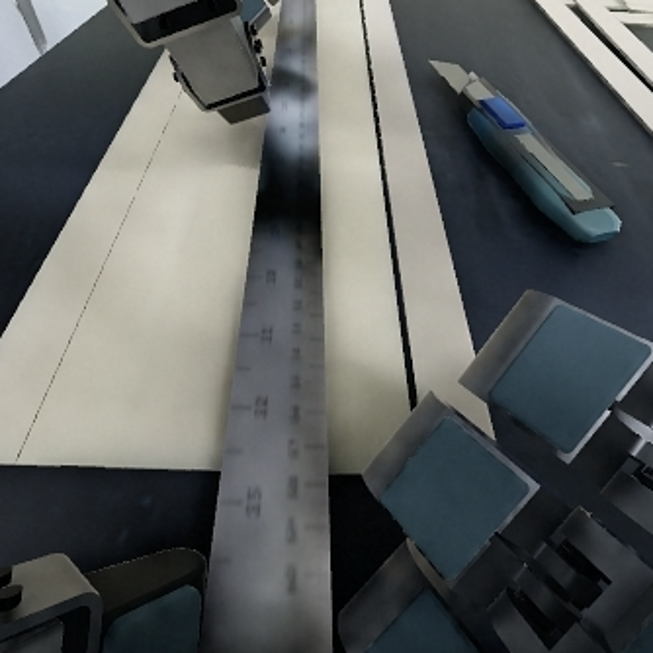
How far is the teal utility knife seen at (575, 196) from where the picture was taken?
17.5 centimeters

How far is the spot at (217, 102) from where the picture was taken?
16.7 centimeters

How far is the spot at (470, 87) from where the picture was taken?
22.3 centimeters

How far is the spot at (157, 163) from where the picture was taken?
18.3 centimeters

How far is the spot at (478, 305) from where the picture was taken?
15.6 centimeters

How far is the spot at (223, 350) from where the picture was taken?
13.4 centimeters

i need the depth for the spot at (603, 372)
6.3 centimeters

